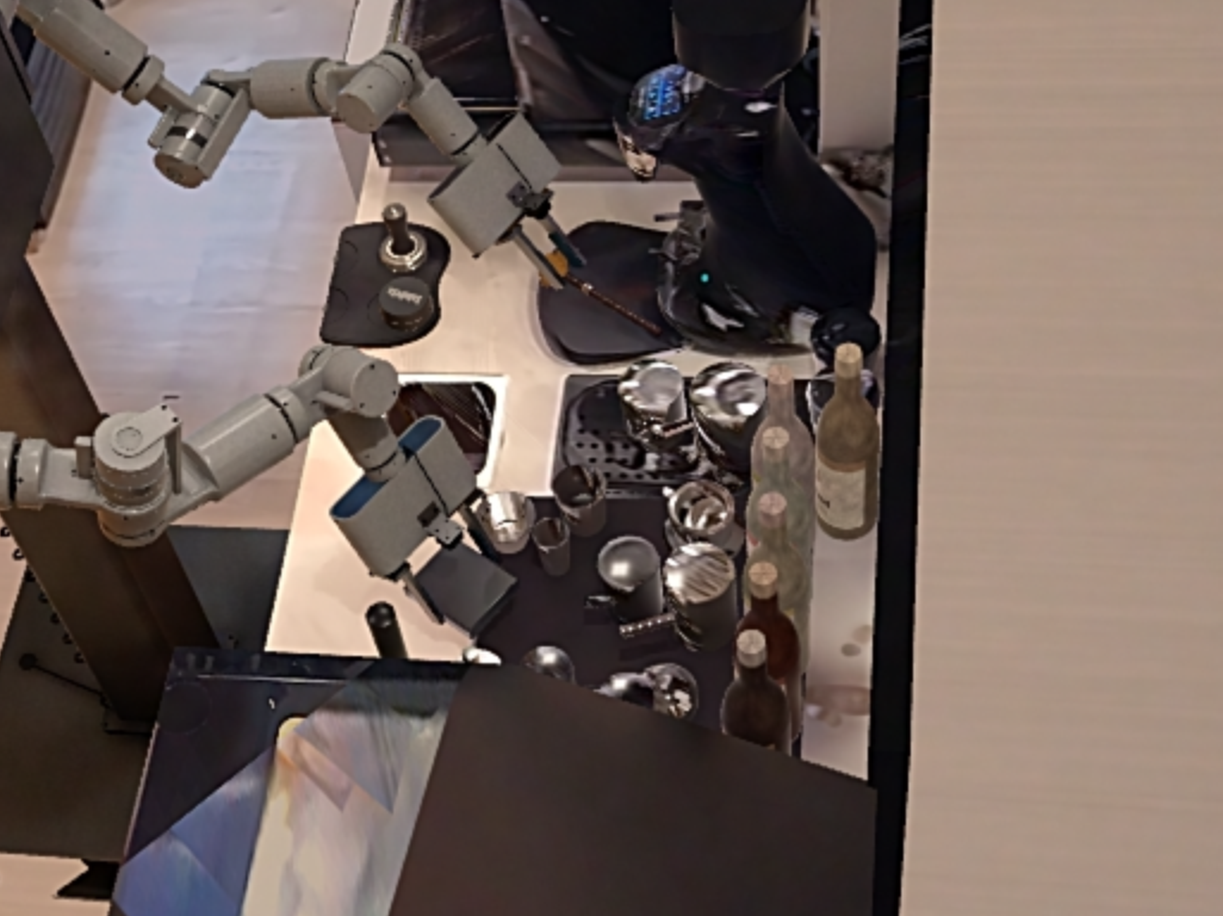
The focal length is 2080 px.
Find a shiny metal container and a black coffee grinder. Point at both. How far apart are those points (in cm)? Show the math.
Shiny metal container: at (723, 399), depth ≈ 235.6 cm
Black coffee grinder: at (783, 234), depth ≈ 234.3 cm
Offset in the image plane ≈ 19.6 cm
Depth offset = 235.6 - 234.3 = 1.3 cm
Straight-line distance = √(offset in the image plane² + depth offset²) = √(19.6² + 1.3²) = 19.6 cm
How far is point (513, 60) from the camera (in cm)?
254.0
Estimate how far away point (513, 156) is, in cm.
247.8
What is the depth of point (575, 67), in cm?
253.5
